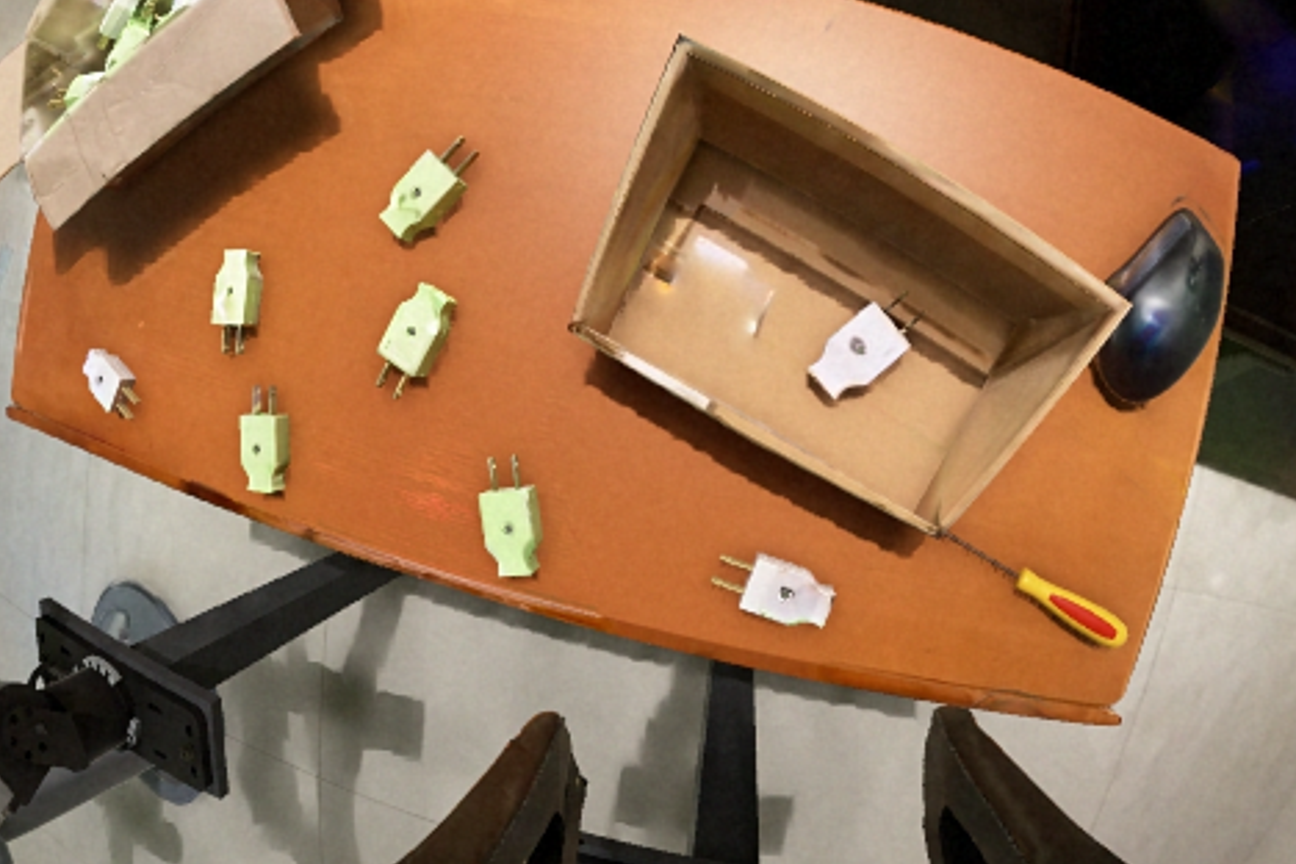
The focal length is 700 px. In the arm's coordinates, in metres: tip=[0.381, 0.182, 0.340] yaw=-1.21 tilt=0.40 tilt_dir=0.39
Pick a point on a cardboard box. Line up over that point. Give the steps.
Cardboard box: at (195, 70)
Where the gripper would land: (745, 481)
Error right in the image ≈ -0.287 m
Error up in the image ≈ 0.224 m
Image right, in the arm's axes = (cos(yaw), sin(yaw)) = (cos(-1.21), sin(-1.21)) = (0.353, -0.936)
Image up, in the arm's axes = (-sin(yaw), cos(yaw)) = (0.936, 0.353)
Move = error right × image right + error up × image up = -0.287 × (0.353, -0.936) + 0.224 × (0.936, 0.353) = (0.108, 0.348) m
Goal = tip + move = (0.381, 0.182) + (0.108, 0.348) = (0.489, 0.530) m
Length of the move = √(0.108² + 0.348²) = 0.364 m
Lined up before moving (within 0.02 m)? 0.364 ≥ 0.02, so no
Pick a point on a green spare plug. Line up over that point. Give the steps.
Green spare plug: at (419, 203)
Where the gripper would land: (745, 481)
Error right in the image ≈ -0.168 m
Error up in the image ≈ 0.147 m
Image right, in the arm's axes = (cos(yaw), sin(yaw)) = (cos(-1.21), sin(-1.21)) = (0.353, -0.936)
Image up, in the arm's axes = (-sin(yaw), cos(yaw)) = (0.936, 0.353)
Move = error right × image right + error up × image up = -0.168 × (0.353, -0.936) + 0.147 × (0.936, 0.353) = (0.078, 0.209) m
Goal = tip + move = (0.381, 0.182) + (0.078, 0.209) = (0.459, 0.391) m
Length of the move = √(0.078² + 0.209²) = 0.223 m
Lined up before moving (within 0.02 m)? 0.223 ≥ 0.02, so no
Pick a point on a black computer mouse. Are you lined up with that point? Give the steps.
Black computer mouse: at (1170, 297)
Where the gripper would land: (745, 481)
Error right in the image ≈ 0.220 m
Error up in the image ≈ 0.096 m
Image right, in the arm's axes = (cos(yaw), sin(yaw)) = (cos(-1.21), sin(-1.21)) = (0.353, -0.936)
Image up, in the arm's axes = (-sin(yaw), cos(yaw)) = (0.936, 0.353)
Move = error right × image right + error up × image up = 0.220 × (0.353, -0.936) + 0.096 × (0.936, 0.353) = (0.168, -0.172) m
Goal = tip + move = (0.381, 0.182) + (0.168, -0.172) = (0.549, 0.010) m
Length of the move = √(0.168² + (-0.172)²) = 0.240 m
Lined up (within 0.02 m)? 0.240 ≥ 0.02, so no
